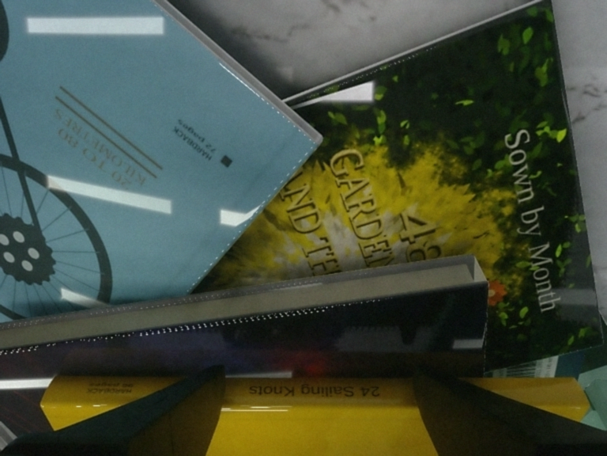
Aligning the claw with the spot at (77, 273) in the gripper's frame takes 0.103 m to the left and 0.029 m up.
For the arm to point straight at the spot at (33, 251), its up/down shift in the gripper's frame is 0.039 m up.
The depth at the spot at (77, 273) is 0.188 m.
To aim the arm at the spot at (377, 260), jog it 0.026 m to the right and 0.034 m up.
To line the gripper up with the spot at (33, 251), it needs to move 0.122 m to the left.
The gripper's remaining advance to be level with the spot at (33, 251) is 0.032 m.
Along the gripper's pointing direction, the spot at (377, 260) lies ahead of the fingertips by 0.031 m.
